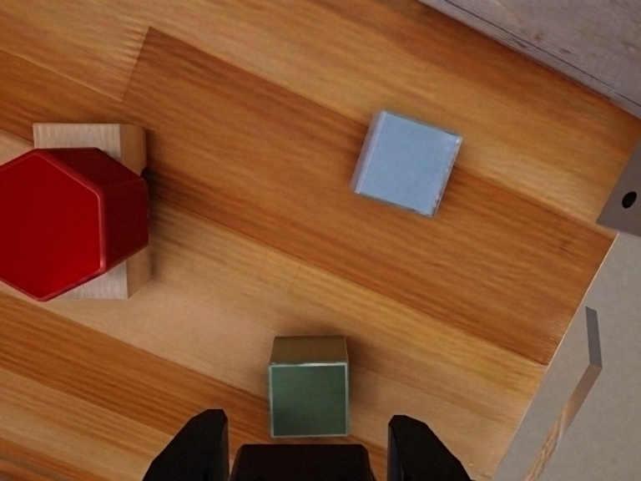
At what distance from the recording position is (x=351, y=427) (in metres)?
0.241

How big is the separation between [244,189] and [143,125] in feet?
0.149

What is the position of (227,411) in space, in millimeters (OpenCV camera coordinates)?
(-39, 72, 240)

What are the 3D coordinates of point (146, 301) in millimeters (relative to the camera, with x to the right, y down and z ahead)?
(-71, 25, 231)

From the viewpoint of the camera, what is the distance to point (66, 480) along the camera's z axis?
0.245m

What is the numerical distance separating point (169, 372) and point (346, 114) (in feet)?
0.420

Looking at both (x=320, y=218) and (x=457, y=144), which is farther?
(x=320, y=218)

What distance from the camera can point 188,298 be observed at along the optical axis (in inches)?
9.10

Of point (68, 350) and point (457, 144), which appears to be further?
point (68, 350)

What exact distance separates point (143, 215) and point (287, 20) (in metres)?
0.091

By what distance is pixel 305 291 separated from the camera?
231 millimetres

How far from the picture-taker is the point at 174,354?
23.5cm

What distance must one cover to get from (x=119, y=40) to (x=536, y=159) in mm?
166

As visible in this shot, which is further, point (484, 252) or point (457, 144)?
point (484, 252)

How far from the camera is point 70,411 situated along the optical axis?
0.239 meters

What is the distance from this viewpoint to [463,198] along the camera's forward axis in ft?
0.738

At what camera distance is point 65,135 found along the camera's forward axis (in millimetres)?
190
